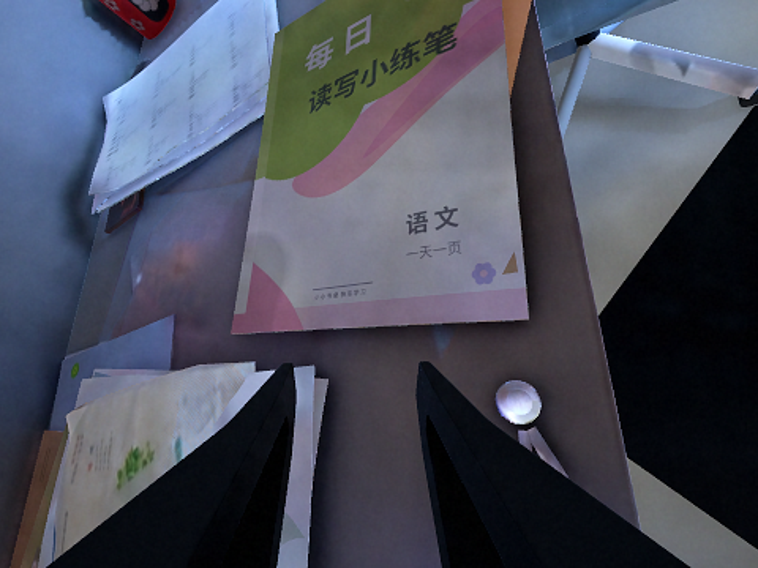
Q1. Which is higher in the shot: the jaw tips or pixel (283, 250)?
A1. pixel (283, 250)

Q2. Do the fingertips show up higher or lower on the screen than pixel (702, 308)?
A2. lower

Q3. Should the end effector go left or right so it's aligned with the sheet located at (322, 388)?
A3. left

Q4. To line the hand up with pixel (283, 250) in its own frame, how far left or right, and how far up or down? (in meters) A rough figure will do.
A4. 0.05m to the left / 0.04m down

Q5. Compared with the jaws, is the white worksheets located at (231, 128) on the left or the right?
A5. left

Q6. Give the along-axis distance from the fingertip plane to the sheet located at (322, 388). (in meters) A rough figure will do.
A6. 0.08m

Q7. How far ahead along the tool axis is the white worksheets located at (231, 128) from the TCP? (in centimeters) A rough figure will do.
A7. 33cm

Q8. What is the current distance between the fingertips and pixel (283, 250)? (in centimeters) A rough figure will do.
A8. 18cm

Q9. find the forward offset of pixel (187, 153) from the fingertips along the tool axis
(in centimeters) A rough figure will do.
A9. 34cm

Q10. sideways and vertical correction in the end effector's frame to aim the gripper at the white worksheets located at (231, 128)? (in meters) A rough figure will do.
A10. 0.12m to the left / 0.02m up

